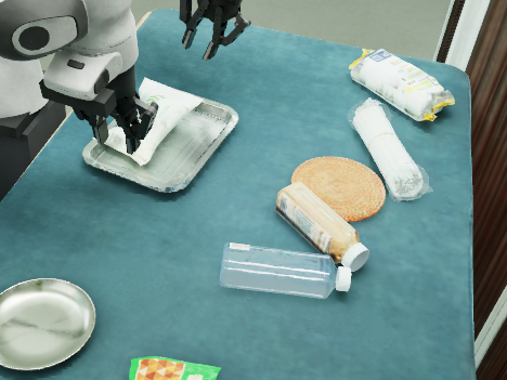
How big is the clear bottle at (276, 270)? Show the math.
Real size ≈ 15.9 cm
Edge pixels: (221, 264), (339, 278)
Size in pixels = √((339 - 221)² + (278 - 264)²) = 119 px
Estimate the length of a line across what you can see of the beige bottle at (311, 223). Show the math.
Real size ≈ 5.9 cm
Edge pixels: (302, 235), (328, 205)
Size in pixels = √((328 - 302)² + (235 - 205)²) = 40 px
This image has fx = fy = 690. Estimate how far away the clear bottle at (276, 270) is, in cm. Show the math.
Distance from the camera = focal length · real size / size in pixels = 690 · 15.9 / 119 = 92.2 cm
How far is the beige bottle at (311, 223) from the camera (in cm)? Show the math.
Distance from the camera = focal length · real size / size in pixels = 690 · 5.9 / 40 = 101.8 cm
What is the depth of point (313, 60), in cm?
142.3
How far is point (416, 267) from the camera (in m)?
1.00
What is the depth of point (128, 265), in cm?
94.0
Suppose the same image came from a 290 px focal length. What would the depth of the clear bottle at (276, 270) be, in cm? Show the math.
Distance from the camera = focal length · real size / size in pixels = 290 · 15.9 / 119 = 38.7 cm
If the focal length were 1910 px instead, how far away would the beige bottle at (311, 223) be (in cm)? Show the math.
Distance from the camera = focal length · real size / size in pixels = 1910 · 5.9 / 40 = 281.7 cm
